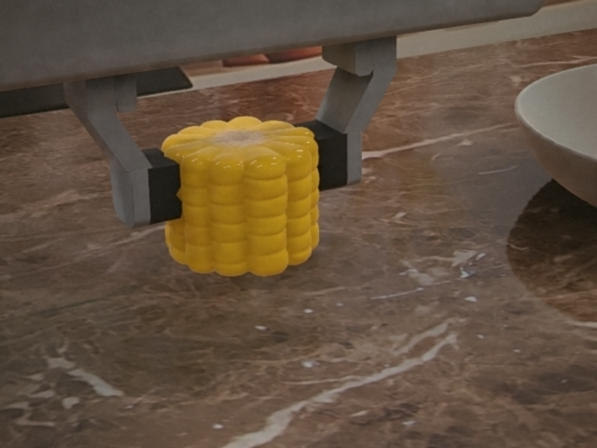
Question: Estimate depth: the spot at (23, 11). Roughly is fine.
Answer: 0.32 m.

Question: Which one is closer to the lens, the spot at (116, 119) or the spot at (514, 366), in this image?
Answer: The spot at (116, 119).

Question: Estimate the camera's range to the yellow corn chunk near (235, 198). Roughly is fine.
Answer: 0.36 m.

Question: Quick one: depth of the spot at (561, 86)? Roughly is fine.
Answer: 0.69 m.

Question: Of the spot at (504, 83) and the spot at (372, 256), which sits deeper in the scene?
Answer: The spot at (504, 83).

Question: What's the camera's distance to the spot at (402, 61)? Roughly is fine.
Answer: 0.89 m.

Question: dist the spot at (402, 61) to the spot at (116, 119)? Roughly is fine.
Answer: 0.57 m.

